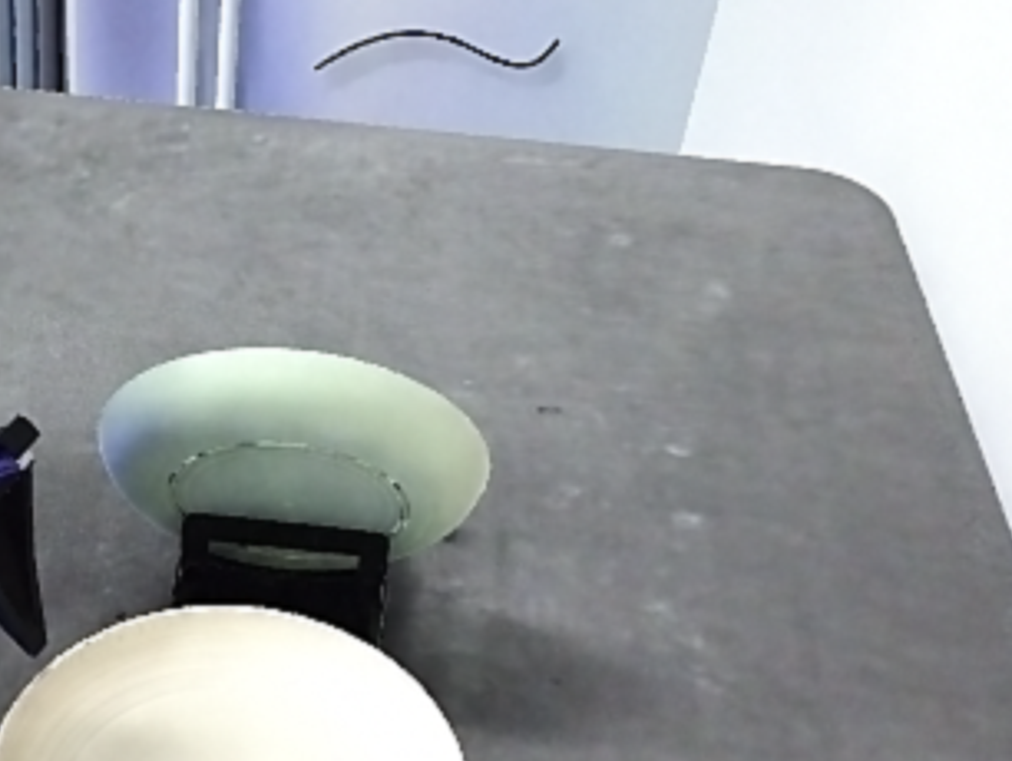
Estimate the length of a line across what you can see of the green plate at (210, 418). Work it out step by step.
Real size ≈ 19.0 cm
Edges: (99, 428), (489, 471)
Size in the image = √((489 − 99)² + (471 − 428)²) = 392 px
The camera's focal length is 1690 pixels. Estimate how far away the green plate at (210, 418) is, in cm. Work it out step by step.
Depth = focal length × real size / size in the image = 1690 × 19.0 / 392 = 81.9 cm
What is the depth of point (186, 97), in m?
2.01
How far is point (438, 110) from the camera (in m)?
2.03
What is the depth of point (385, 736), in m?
0.74
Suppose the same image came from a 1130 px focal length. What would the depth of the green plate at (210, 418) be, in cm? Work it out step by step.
Depth = focal length × real size / size in the image = 1130 × 19.0 / 392 = 54.8 cm
